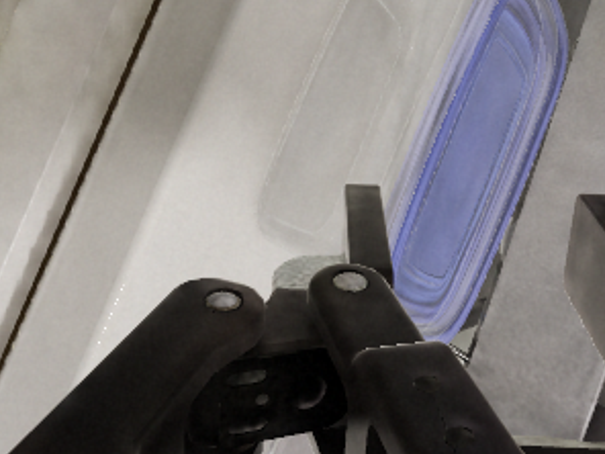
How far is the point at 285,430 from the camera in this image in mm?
124

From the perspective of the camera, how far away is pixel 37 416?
11.95 inches

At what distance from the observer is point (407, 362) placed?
0.099 metres

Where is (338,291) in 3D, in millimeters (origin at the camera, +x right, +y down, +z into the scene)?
(5, 9, 121)

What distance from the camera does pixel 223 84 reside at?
0.982 feet

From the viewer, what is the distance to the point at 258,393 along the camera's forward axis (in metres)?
0.120

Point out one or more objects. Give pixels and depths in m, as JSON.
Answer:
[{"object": "purple lunchbox lid", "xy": [438, 183], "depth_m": 0.322}, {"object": "clear lunchbox", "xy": [407, 46], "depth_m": 0.314}]

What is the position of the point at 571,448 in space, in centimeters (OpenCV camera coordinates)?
(3.0, 2.5, 9.8)

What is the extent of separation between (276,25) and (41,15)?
0.108 metres

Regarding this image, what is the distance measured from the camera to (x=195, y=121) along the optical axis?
295 millimetres

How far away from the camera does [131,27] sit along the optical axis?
341mm

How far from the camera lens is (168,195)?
297mm
